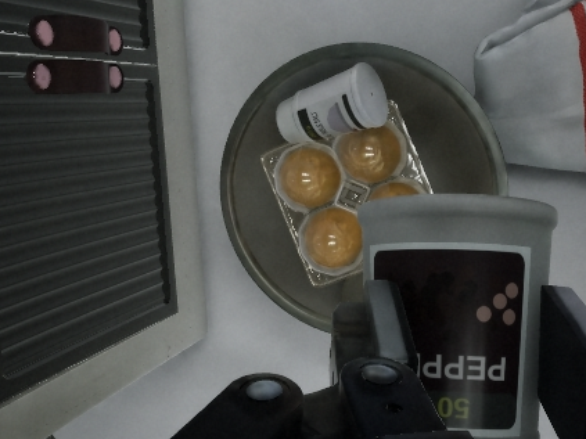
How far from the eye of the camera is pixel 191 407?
685 mm

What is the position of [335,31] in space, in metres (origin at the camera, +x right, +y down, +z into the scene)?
(0.033, -0.143, 0.583)

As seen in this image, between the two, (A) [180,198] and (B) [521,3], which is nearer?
(B) [521,3]

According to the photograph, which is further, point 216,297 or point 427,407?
point 216,297

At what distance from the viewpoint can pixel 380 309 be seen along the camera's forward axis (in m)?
0.146

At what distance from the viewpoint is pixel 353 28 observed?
57.8 cm

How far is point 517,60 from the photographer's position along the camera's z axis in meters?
0.476

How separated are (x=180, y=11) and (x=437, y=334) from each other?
20.37 inches

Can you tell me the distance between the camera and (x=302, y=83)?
1.764ft

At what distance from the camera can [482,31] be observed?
1.790ft

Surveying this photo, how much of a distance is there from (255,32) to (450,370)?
1.612 ft

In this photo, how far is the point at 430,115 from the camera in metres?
0.556

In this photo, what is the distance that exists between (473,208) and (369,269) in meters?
0.028

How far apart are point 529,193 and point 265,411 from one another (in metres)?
0.479

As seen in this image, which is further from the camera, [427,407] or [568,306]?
[568,306]

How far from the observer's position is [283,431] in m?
0.107

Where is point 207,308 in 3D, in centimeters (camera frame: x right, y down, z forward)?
(-7.4, 7.6, 66.3)

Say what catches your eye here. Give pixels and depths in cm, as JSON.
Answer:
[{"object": "white container", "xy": [335, 117], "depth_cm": 50.2}]
